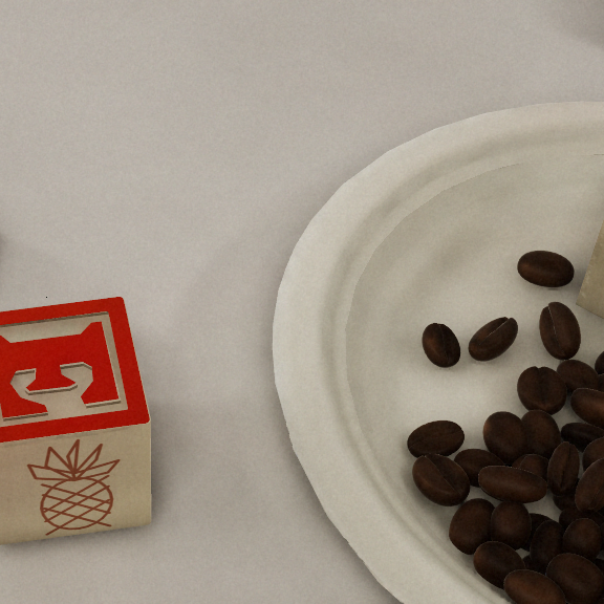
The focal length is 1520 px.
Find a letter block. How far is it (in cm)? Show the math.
Pixel: (69, 435)
Edge pixels: (47, 305), (76, 534)
Apparent size = sqrt((76 - 47)**2 + (534 - 305)**2) = 231 px
Physical size ~ 4.2 cm
Distance from the camera = focal length * physical size / apparent size = 1520 * 4.2 / 231 = 27.6 cm
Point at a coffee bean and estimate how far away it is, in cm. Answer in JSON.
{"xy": [564, 471], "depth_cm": 27.4}
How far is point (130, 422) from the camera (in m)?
0.254
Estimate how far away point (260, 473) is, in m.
0.286
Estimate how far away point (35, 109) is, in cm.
35.5
